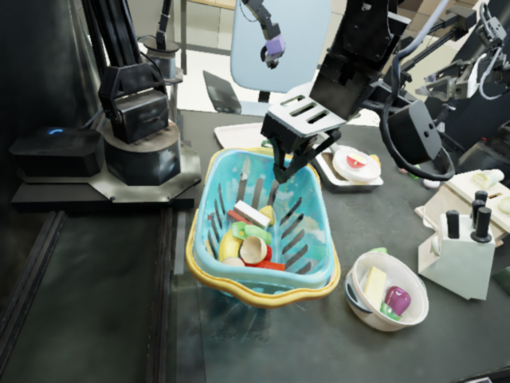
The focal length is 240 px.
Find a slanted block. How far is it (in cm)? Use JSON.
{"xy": [464, 270], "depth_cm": 42.1}
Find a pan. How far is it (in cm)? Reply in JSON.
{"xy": [366, 174], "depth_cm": 61.7}
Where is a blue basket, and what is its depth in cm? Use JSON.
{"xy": [203, 270], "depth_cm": 27.3}
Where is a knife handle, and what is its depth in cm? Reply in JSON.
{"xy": [453, 215], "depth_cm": 37.9}
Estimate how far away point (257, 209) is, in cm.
49.5
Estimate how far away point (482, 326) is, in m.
0.42
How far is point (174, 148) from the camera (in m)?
0.43
